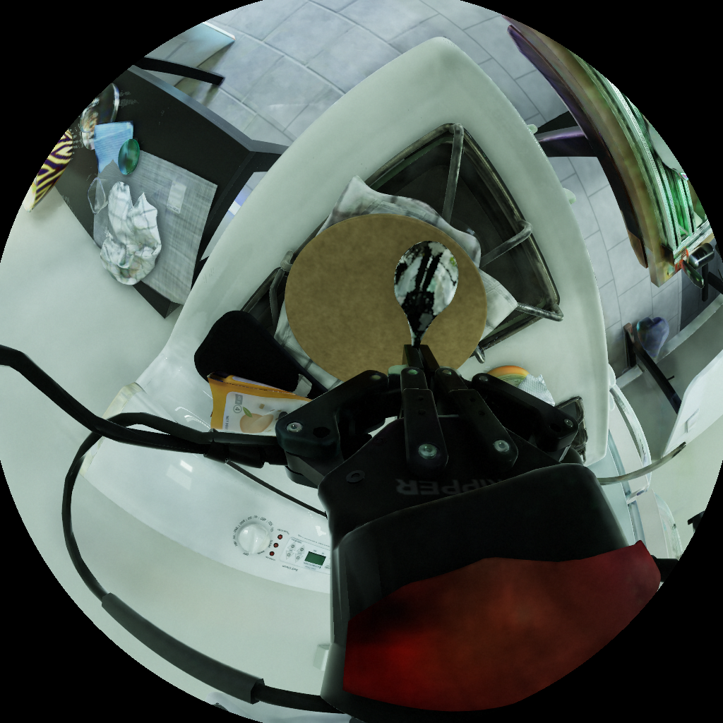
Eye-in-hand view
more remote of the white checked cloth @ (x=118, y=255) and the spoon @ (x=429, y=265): white checked cloth
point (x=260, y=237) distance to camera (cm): 23
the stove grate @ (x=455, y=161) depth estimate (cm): 14
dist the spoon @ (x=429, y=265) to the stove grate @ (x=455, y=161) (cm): 10
